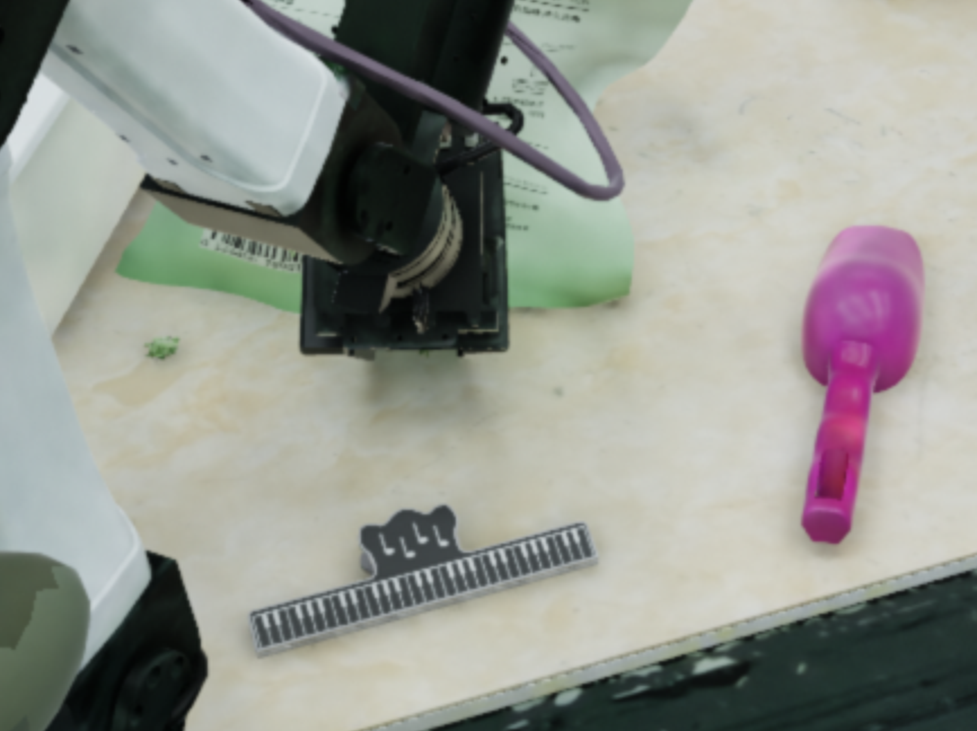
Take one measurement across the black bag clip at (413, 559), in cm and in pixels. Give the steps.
Real size ≈ 4.7 cm
Opposite edges: (400, 509), (428, 611)
Size in pixels = √((428 - 400)² + (611 - 509)²) = 106 px
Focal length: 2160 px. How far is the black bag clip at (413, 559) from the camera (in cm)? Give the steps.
Depth = focal length · real size / size in pixels = 2160 · 4.7 / 106 = 95.8 cm
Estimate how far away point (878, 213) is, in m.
1.131
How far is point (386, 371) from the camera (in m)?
1.038
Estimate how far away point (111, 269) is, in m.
1.108
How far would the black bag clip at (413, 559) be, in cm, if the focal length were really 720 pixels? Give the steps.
Depth = focal length · real size / size in pixels = 720 · 4.7 / 106 = 31.9 cm
